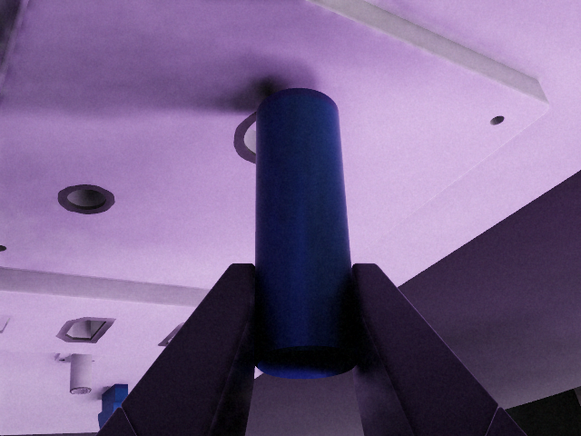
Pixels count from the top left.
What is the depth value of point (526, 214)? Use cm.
21.4 cm
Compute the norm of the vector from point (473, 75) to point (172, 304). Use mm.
125 mm
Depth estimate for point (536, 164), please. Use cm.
17.7 cm
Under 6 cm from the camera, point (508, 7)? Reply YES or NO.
NO
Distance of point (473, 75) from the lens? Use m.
0.125 m
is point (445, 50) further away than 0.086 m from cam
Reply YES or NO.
YES
